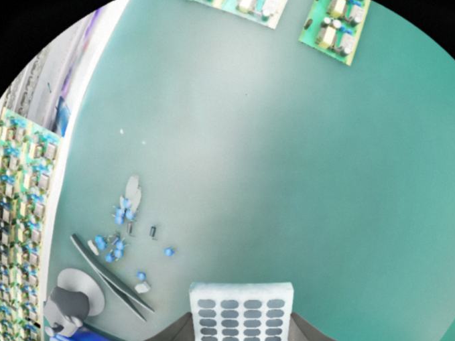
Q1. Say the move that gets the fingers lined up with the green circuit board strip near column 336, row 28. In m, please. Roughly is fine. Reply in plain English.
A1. Relative to where the gripper currently aims, the green circuit board strip near column 336, row 28 lies 0.07m right and 0.17m up.

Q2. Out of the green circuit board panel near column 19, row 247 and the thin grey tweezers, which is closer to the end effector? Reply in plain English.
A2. Between the green circuit board panel near column 19, row 247 and the thin grey tweezers, the closer to the fingers is the thin grey tweezers.

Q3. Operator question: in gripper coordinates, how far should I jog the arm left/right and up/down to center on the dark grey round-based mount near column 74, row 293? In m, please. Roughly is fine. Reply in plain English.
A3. Aligning the claw with the dark grey round-based mount near column 74, row 293 in the tool frame takes 0.15m left and 0.05m down.

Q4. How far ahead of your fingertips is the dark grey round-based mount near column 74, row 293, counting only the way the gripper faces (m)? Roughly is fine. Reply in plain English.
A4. Projected onto the approach axis, the distance from the fingertips to the dark grey round-based mount comes to 0.07m.

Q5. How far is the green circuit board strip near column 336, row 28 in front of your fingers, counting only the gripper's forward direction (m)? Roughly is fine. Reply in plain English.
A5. The green circuit board strip near column 336, row 28 lies ahead of the gripper tips, along the gripper axis, by 0.09m.

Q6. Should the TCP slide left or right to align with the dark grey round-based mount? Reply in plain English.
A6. To line up with the dark grey round-based mount, the gripper must shift left.

